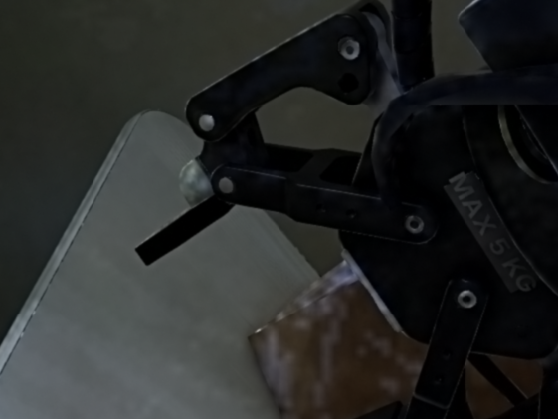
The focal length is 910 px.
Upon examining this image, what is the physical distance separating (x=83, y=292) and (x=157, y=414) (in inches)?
4.04

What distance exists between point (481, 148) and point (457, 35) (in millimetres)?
656

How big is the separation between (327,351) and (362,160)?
0.532 m

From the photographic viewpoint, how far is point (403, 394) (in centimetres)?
75.0

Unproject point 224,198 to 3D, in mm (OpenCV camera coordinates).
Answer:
(-16, -3, 271)

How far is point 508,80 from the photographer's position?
0.143 m

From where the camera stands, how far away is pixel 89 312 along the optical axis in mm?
644

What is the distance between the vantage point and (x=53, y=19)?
89.4 cm

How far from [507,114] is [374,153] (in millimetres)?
56

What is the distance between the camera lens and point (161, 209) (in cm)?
79.7

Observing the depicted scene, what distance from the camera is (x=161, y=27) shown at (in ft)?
2.905

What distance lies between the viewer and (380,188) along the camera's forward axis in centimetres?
24.3

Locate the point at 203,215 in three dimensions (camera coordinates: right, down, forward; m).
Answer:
(-0.023, 0.002, 0.279)

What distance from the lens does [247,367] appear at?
0.779 metres

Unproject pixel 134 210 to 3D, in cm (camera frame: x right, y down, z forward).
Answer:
(-11.9, 0.2, 76.1)

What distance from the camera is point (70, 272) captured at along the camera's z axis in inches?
25.57
